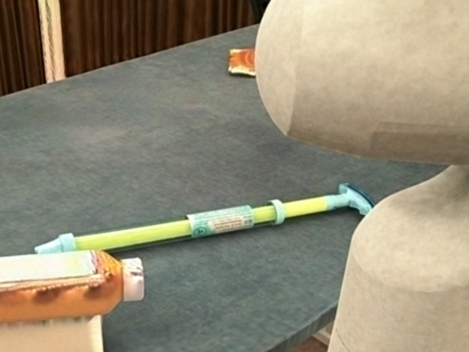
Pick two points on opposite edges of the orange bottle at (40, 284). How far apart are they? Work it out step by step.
True size ≈ 6.2 cm
Endpoints: (38, 254), (44, 320)
Size in pixels = √((44 - 38)² + (320 - 254)²) = 66 px
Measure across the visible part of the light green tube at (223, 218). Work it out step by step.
True size ≈ 41.7 cm
Endpoints: (40, 245), (370, 197)
Size in pixels = √((370 - 40)² + (245 - 197)²) = 333 px
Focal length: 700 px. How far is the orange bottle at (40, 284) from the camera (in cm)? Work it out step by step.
Distance from the camera = focal length × true size / size in pixels = 700 × 6.2 / 66 = 65.8 cm
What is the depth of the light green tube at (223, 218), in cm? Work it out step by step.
Distance from the camera = focal length × true size / size in pixels = 700 × 41.7 / 333 = 87.7 cm
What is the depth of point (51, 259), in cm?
63.4
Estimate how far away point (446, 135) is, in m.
0.354
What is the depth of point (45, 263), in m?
0.629
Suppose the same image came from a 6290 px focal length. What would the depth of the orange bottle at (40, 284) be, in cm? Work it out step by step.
Distance from the camera = focal length × true size / size in pixels = 6290 × 6.2 / 66 = 590.9 cm
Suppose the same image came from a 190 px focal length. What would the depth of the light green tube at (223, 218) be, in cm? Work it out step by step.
Distance from the camera = focal length × true size / size in pixels = 190 × 41.7 / 333 = 23.8 cm
